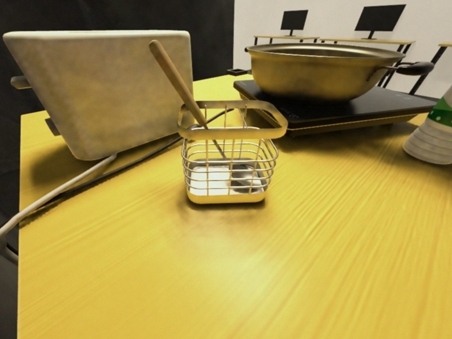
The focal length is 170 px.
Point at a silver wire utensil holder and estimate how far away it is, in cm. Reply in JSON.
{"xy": [207, 180], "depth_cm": 17.8}
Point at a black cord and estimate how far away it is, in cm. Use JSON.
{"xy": [90, 183], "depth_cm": 22.5}
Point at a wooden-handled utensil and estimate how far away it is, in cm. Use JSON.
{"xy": [165, 65], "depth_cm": 17.0}
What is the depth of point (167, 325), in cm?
12.3
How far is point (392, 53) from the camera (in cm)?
31.9
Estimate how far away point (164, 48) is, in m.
0.244
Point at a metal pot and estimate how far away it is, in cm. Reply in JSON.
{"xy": [357, 64], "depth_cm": 24.6}
